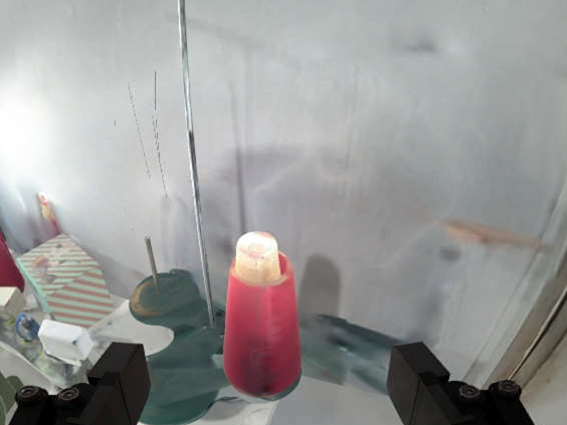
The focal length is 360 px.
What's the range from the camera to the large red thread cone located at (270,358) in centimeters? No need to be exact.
29 centimetres
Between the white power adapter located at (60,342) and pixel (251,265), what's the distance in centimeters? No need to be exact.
30 centimetres
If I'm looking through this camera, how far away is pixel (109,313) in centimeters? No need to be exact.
53 centimetres
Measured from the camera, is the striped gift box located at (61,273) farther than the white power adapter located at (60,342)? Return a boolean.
true
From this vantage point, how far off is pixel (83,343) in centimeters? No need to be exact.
38 centimetres
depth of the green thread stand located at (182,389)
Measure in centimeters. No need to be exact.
33 centimetres
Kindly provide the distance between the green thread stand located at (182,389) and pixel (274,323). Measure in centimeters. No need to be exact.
15 centimetres
